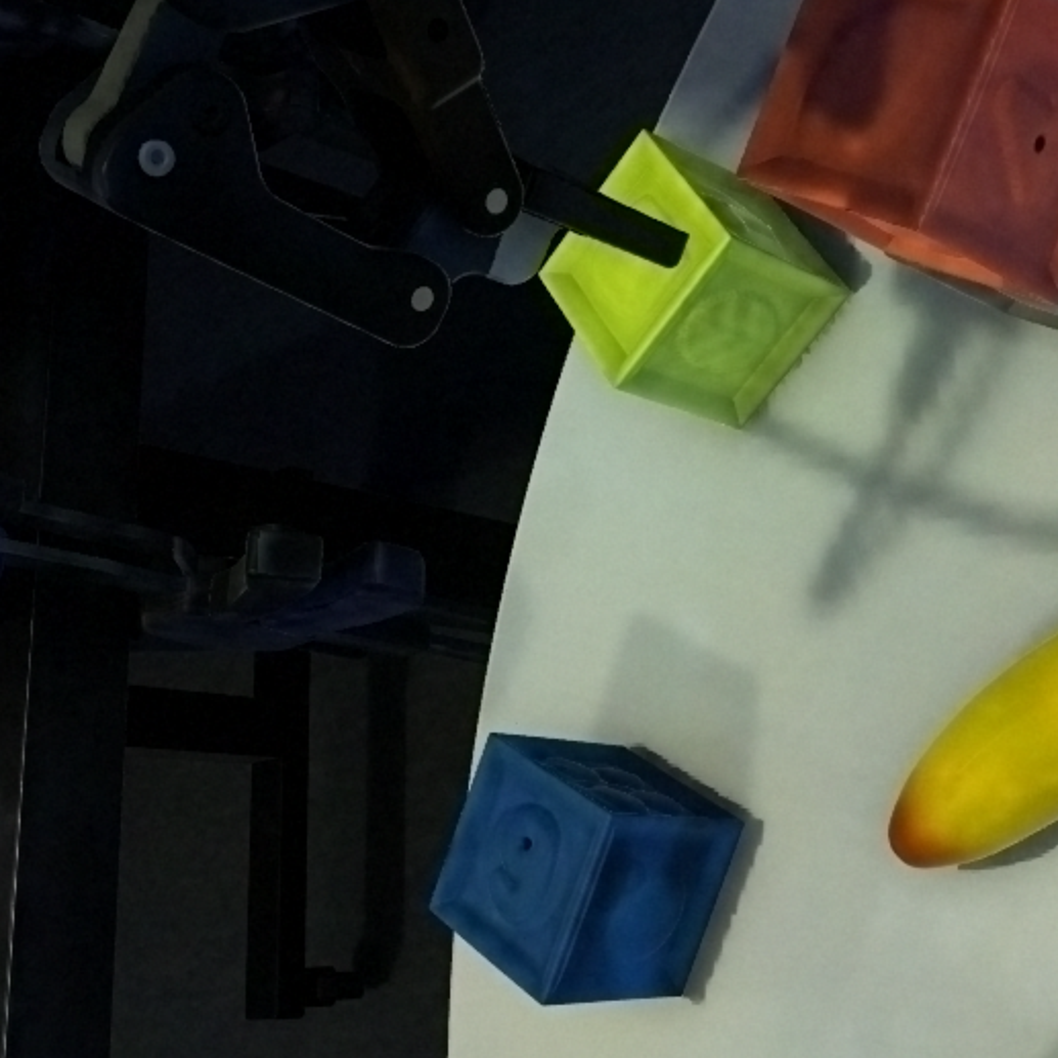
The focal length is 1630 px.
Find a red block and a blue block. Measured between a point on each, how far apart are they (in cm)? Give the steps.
Red block: pixel (1020, 121), depth: about 32.1 cm
Blue block: pixel (645, 850), depth: about 43.5 cm
Gap in the image plane: about 18.3 cm
Depth gap = 43.5 - 32.1 = 11.4 cm
Distance = sqrt(gap in the image plane^2 + depth gap^2) = sqrt(18.3^2 + 11.4^2) = 21.6 cm
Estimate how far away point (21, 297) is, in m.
0.618
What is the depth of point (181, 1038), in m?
1.979
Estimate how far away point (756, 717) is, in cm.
46.0
